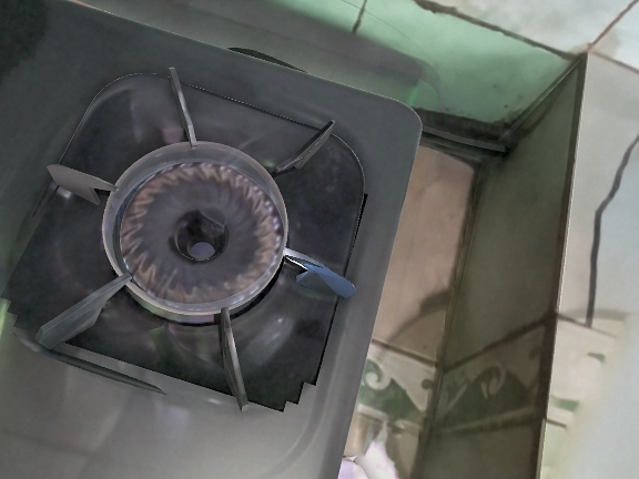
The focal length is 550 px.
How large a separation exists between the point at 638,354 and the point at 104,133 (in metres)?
0.411

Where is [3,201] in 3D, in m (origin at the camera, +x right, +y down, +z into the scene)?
(-0.215, -0.026, 0.362)

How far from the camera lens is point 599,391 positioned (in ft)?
1.220

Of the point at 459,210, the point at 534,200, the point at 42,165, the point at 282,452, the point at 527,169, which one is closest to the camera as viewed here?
the point at 282,452

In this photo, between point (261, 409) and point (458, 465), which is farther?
point (458, 465)

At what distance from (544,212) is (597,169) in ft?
0.168

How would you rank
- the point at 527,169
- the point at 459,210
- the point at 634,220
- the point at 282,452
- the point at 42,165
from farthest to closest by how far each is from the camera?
the point at 459,210 → the point at 527,169 → the point at 634,220 → the point at 42,165 → the point at 282,452

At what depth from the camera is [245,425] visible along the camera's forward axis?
1.122ft

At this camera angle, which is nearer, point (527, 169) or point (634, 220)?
point (634, 220)

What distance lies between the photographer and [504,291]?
1.601 feet

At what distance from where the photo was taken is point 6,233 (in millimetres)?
354

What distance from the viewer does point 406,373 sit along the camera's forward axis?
553 mm

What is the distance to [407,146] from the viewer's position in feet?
1.493

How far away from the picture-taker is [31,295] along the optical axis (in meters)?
0.350

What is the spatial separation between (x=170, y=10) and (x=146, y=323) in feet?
1.281

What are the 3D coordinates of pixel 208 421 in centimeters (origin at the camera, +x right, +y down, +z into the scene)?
(-7.0, 11.4, 33.9)

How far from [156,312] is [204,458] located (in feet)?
0.400

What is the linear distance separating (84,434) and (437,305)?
37.7 centimetres

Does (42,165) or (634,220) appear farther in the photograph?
(634,220)

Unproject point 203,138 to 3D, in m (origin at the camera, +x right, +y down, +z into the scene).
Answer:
(-0.091, -0.079, 0.424)

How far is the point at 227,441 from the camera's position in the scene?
337 mm

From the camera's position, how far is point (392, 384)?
54.6cm

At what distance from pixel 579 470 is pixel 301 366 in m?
0.183
